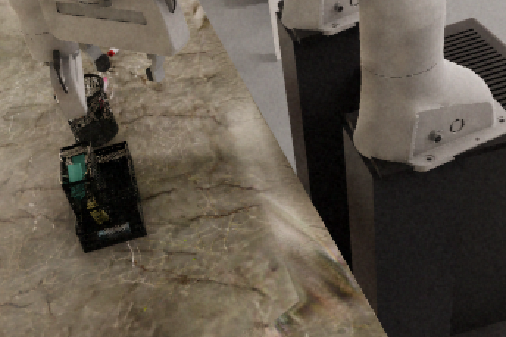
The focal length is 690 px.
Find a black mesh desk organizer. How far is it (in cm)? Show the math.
Location: (122, 200)
Opposite edges: (69, 201), (136, 182)
Span in the image = √((136 − 69)² + (201 − 182)²) = 70 px
Physical span ≈ 11.1 cm
Distance from the camera = focal length × physical span / span in the image = 690 × 11.1 / 70 = 109.4 cm
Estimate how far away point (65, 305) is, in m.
0.991
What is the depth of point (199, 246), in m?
1.009
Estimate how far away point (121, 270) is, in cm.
101.4
